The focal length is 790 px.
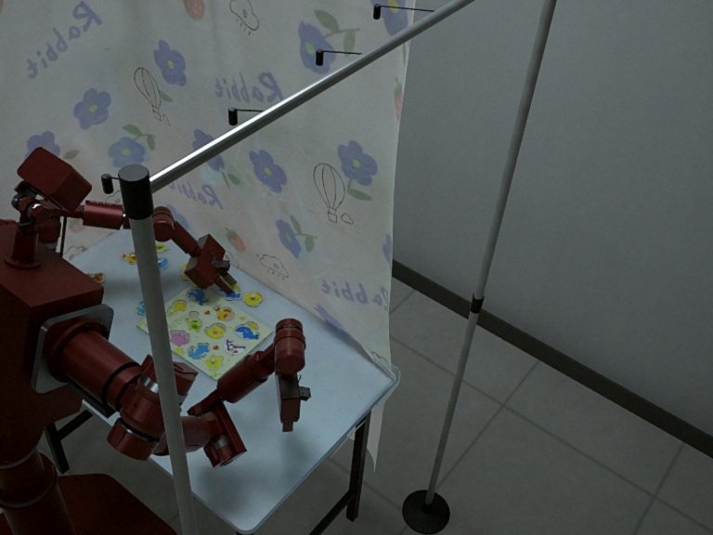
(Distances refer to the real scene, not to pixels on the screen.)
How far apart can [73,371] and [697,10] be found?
178.7cm

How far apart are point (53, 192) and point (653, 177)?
1774 millimetres

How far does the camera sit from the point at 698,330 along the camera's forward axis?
2614 mm

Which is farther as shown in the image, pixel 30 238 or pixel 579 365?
pixel 579 365

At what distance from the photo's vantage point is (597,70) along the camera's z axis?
2.354 m

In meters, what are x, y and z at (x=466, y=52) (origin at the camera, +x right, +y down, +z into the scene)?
(0.363, -0.709, 2.607)

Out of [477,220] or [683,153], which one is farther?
[477,220]

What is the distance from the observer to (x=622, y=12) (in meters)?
2.217

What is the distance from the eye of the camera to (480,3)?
2.479 meters

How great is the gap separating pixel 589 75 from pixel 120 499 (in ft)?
6.168

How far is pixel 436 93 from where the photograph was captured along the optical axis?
2.772 m

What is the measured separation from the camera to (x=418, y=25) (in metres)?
1.059

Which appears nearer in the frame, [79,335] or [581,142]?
[79,335]

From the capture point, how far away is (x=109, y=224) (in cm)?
199.9

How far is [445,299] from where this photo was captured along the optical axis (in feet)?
10.816

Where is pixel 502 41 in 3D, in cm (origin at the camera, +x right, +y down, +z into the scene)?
(46.3, -71.6, 250.1)

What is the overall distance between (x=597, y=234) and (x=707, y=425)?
81.2 centimetres
